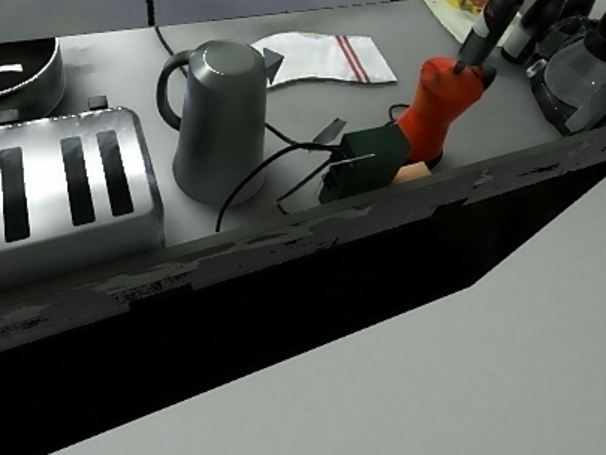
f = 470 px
The grey kettle seen at [207, 156] vs the spot at pixel [50, 6]: is the first one nearer the camera? Return a boolean.

false

The dark pot seen at [53, 84] is less than 60 in from camera, true? Return a boolean.

true

What's the z-distance of the toaster seen at [106, 205] from the camera? Use inches. Answer in a sentence.

Relative to the camera, the toaster seen at [106, 205] sits at a depth of 23.4 in.

How far does the spot at pixel [59, 394] lie from the point of view of this shot? Use inches. Answer in a sentence.

The estimated depth of the spot at pixel [59, 394] from the camera is 42.1 in.

Does the camera see the spot at pixel [326, 30] at a greater distance than the spot at pixel [36, 172]? Return a boolean.

true

How much distance separates the camera from the spot at pixel [98, 397]? Use inches. Answer in a sentence.

The distance between the lens and the spot at pixel [98, 397] is 48.0 in.

What's the depth of the spot at pixel [280, 48] in this frame? Use inches. Answer in a sentence.

The z-distance from the camera to the spot at pixel [280, 48] is 40.6 in.

